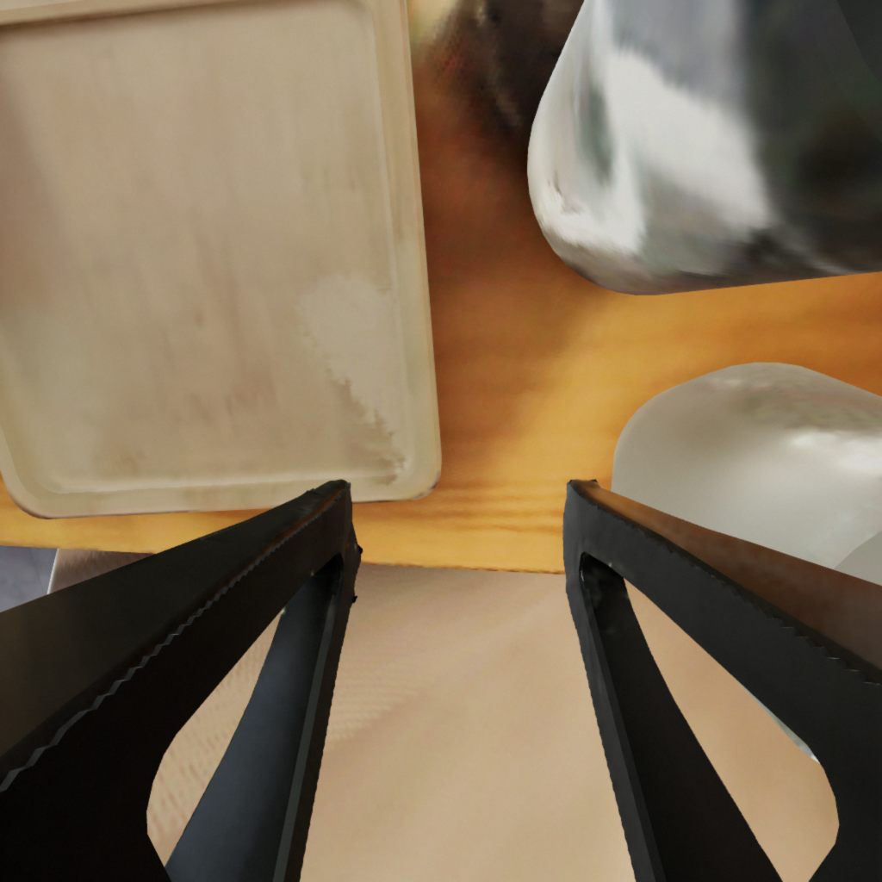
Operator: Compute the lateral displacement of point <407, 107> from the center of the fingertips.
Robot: 0.015 meters left to line up with point <407, 107>.
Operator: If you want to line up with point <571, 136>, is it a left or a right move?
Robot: From what I can see, right.
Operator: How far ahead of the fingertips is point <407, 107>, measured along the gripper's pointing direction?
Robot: 0.130 meters along the approach axis.
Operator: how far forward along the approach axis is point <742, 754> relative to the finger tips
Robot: About 0.058 meters.
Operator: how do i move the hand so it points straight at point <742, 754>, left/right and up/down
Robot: 0.132 meters right and 0.171 meters down.
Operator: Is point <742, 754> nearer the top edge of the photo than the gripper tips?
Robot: No.
